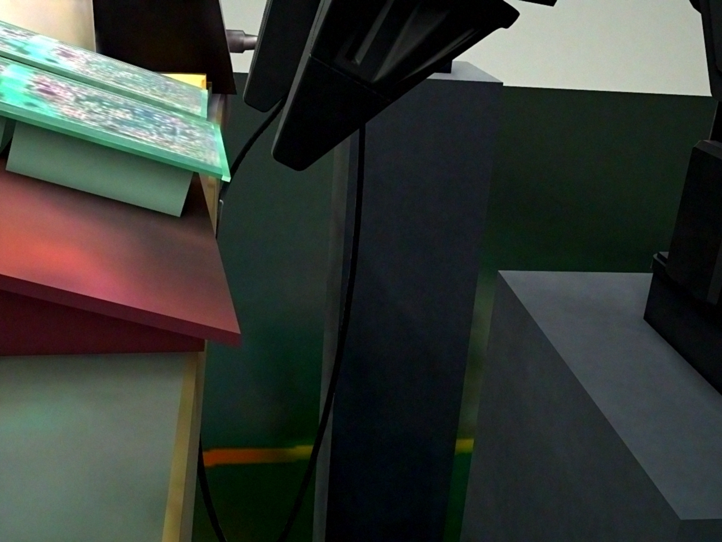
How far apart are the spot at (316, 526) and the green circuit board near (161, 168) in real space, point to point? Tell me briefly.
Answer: Estimated: 85.7 centimetres.
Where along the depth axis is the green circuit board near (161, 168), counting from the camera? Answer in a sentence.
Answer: I'd estimate 25.9 centimetres.
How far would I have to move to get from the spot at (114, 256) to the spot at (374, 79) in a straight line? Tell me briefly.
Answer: Just about 8.8 centimetres.
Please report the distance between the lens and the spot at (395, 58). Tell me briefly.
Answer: Maybe 22.8 centimetres.
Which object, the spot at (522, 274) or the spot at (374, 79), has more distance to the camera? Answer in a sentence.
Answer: The spot at (522, 274) is further.
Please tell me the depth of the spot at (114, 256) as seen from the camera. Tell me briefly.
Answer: Close to 22.0 centimetres.
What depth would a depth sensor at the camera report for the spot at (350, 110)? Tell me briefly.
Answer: 23.6 centimetres from the camera.
